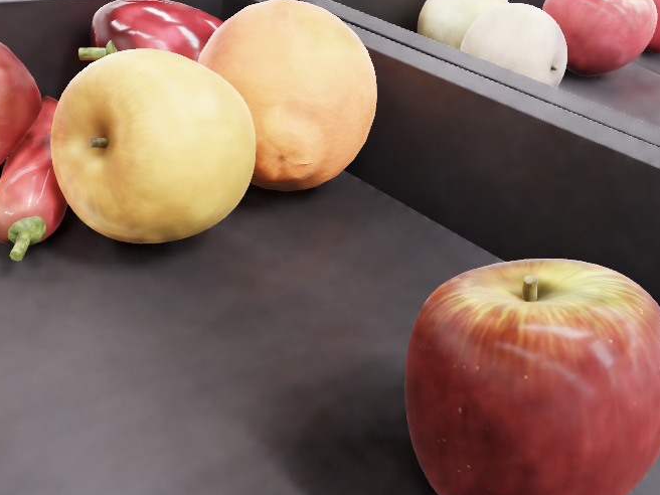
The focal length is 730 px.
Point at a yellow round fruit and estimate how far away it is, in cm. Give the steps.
Location: (188, 162)
Edge pixels: (51, 145), (255, 145)
Size in pixels = 255 - 51 = 204 px
Physical size ~ 8.3 cm
Depth = focal length * physical size / size in pixels = 730 * 8.3 / 204 = 29.7 cm
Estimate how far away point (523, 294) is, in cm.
20.2
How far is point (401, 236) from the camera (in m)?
0.370
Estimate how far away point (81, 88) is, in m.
0.291
